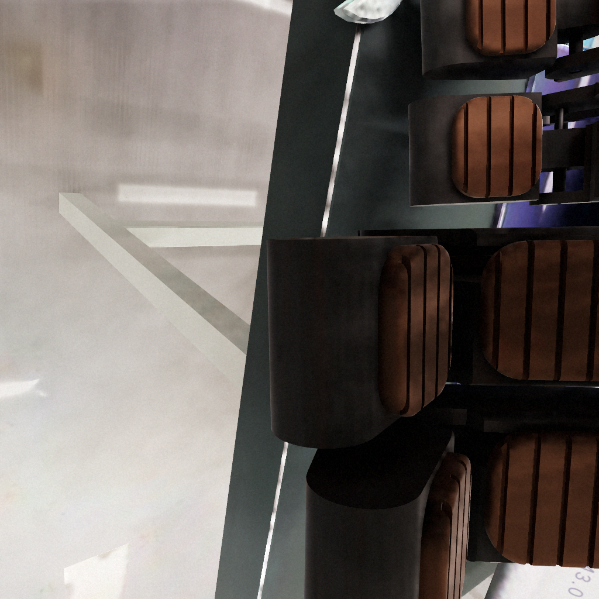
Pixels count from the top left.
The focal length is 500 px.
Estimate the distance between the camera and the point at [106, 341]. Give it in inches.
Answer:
34.5in
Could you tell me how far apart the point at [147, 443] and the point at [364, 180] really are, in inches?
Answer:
39.6in
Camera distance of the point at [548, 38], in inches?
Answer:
3.5in
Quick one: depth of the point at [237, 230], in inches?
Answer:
28.8in
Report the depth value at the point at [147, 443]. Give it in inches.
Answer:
39.9in
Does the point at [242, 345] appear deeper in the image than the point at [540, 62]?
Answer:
Yes
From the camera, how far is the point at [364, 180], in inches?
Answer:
4.5in
